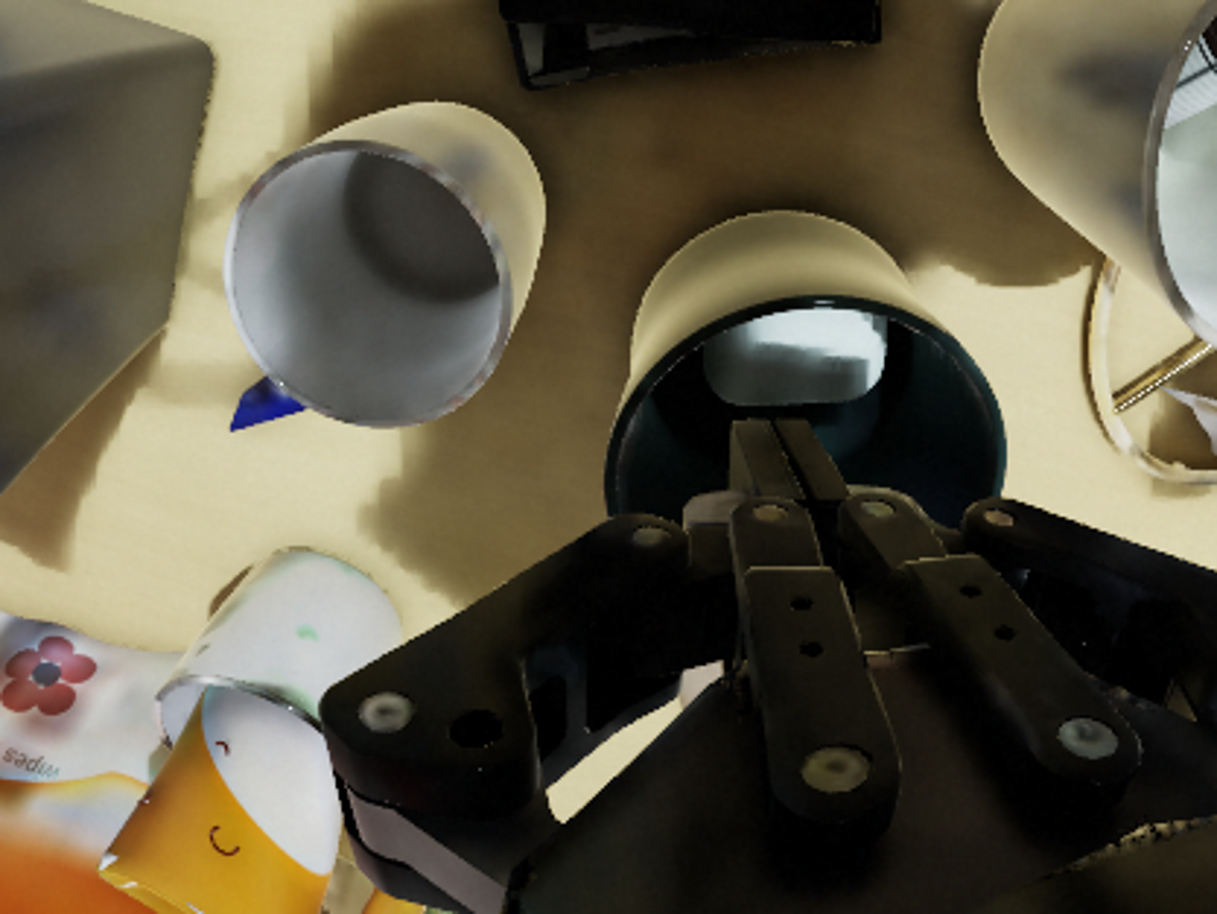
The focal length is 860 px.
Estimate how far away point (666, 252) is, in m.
0.28
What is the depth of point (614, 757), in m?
0.39
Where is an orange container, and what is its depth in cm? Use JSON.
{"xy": [214, 822], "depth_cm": 23.7}
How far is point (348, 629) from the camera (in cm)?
31.0
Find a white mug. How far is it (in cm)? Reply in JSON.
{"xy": [410, 261], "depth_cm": 28.2}
